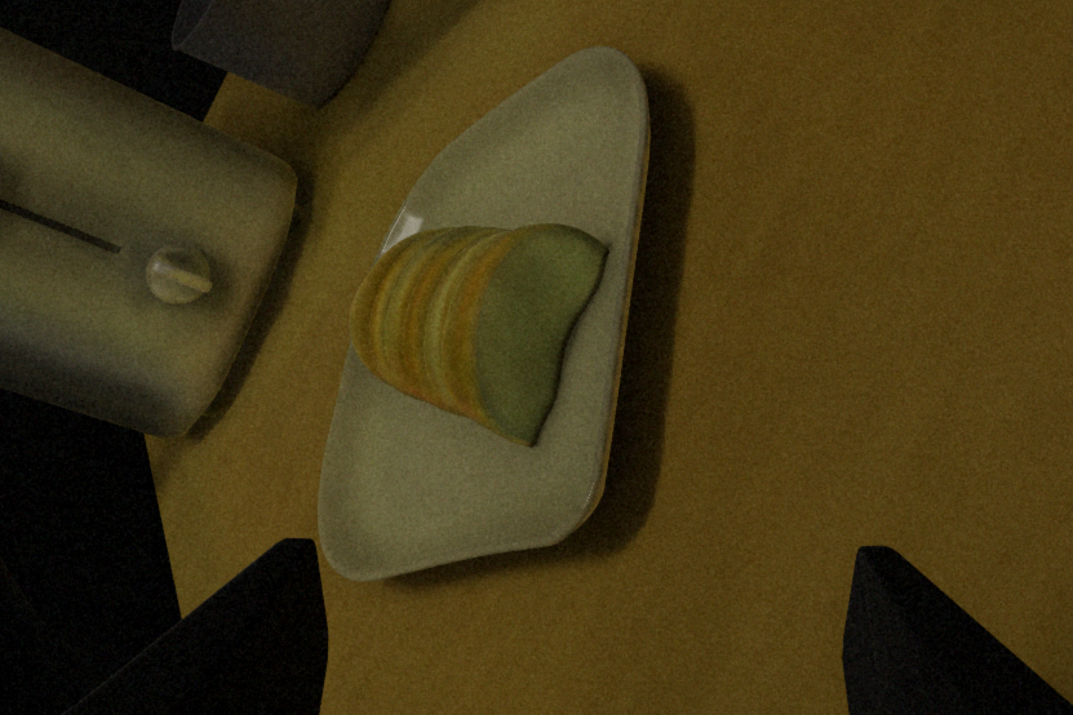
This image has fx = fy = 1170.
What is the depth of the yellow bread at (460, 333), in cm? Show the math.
Real span ≈ 5.1 cm
Edges: (433, 404), (500, 228)
Apparent span = √((500 - 433)² + (404 - 228)²) = 188 px
Distance = focal length × real span / apparent span = 1170 × 5.1 / 188 = 31.7 cm
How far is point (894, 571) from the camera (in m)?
0.099
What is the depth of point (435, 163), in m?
0.382
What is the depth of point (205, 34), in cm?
52.5
